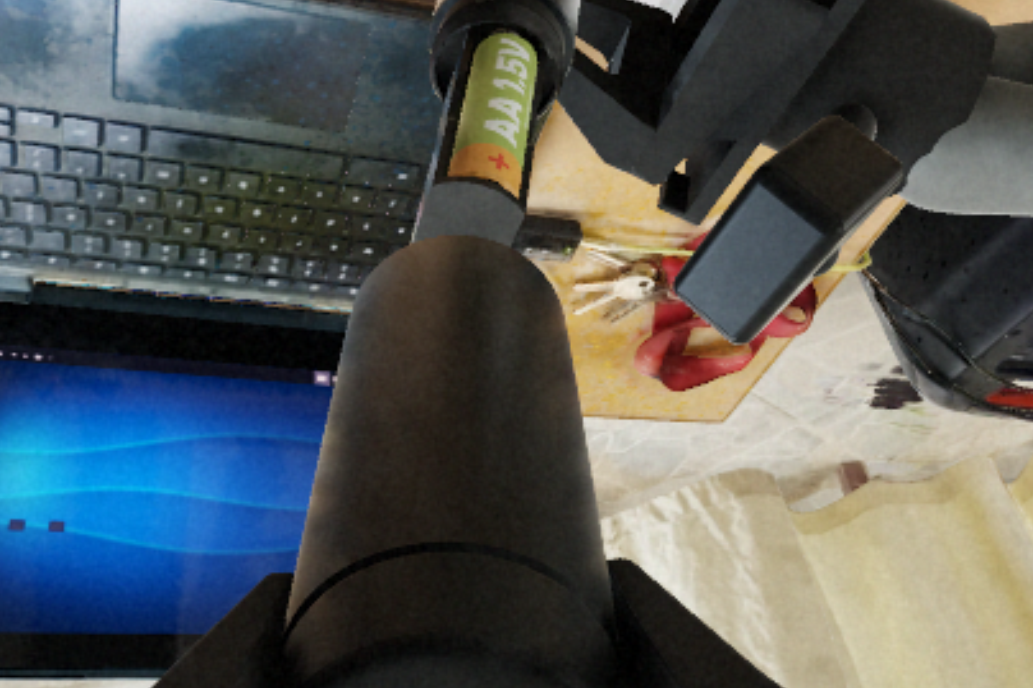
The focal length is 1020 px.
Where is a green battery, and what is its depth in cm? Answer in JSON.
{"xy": [484, 131], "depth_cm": 20.0}
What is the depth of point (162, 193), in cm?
51.2
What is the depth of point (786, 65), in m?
0.266
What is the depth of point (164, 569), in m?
0.512
